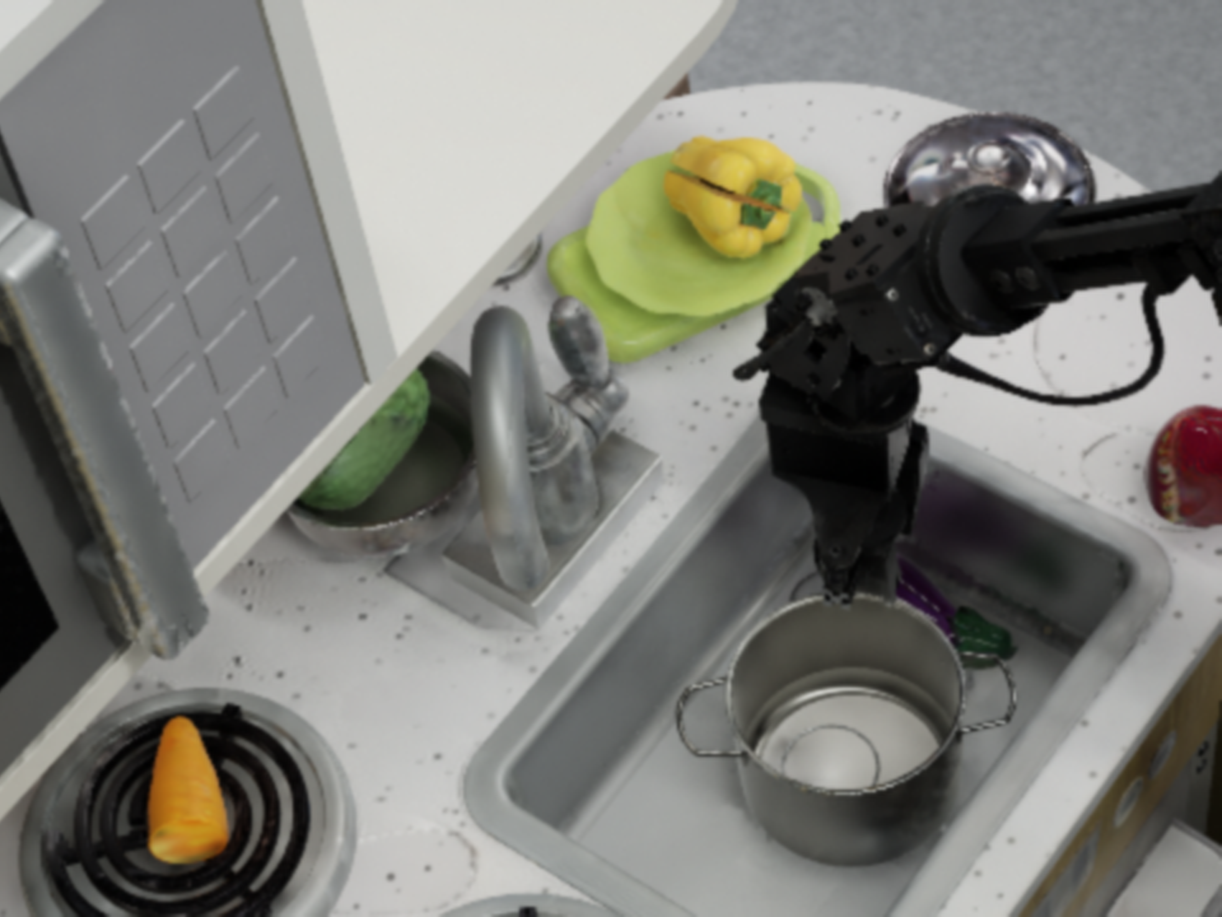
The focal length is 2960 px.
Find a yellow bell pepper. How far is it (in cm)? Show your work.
Location: (716, 166)
Endpoints: (680, 147), (798, 181)
Size in pixels = √((798 - 680)² + (181 - 147)²) = 123 px
True size ≈ 5.3 cm
Depth = focal length × true size / size in pixels = 2960 × 5.3 / 123 = 127.5 cm
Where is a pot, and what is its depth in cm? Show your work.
Location: (800, 668)
Endpoints: (764, 617), (949, 815)
Size in pixels = √((949 - 764)² + (815 - 617)²) = 271 px
True size ≈ 10.7 cm
Depth = focal length × true size / size in pixels = 2960 × 10.7 / 271 = 116.9 cm
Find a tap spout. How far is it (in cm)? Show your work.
Location: (507, 342)
Endpoints: (511, 308), (511, 585)
Size in pixels = 585 - 308 = 277 px
True size ≈ 10.1 cm
Depth = focal length × true size / size in pixels = 2960 × 10.1 / 277 = 107.9 cm
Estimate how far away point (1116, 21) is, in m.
2.068
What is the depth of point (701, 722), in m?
1.239
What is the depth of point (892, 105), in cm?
133.3
